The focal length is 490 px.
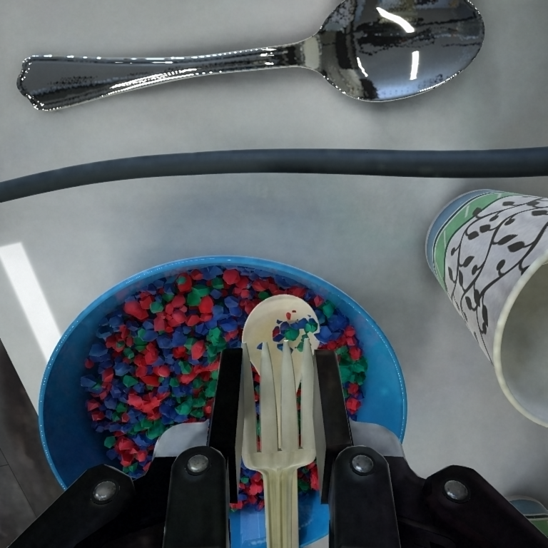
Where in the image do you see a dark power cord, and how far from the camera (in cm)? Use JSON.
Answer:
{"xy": [356, 158], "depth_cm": 15.6}

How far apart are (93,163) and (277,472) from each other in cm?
13.6

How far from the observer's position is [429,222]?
0.899ft

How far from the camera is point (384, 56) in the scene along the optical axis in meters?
0.237

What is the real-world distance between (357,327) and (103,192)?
14.9 centimetres

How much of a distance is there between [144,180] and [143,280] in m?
0.065

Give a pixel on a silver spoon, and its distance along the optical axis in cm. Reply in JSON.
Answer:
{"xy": [411, 46], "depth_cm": 23.2}

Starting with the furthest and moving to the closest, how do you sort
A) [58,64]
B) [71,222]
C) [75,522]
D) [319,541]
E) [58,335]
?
[319,541], [58,335], [71,222], [58,64], [75,522]

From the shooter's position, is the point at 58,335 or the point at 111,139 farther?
the point at 58,335

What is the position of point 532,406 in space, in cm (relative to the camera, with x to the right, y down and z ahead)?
(10.2, 5.2, 19.1)

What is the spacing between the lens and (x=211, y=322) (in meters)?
0.240

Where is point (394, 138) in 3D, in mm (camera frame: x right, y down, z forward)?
(63, -71, 256)

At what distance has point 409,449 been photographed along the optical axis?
1.085 ft

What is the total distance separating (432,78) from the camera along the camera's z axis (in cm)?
22.9

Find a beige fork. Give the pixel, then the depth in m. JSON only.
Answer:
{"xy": [280, 473], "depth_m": 0.170}

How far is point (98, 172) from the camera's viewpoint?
19.0 cm

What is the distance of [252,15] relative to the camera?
231 millimetres

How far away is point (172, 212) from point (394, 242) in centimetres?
12.5

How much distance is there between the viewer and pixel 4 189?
202 millimetres

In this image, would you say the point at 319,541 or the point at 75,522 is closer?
the point at 75,522
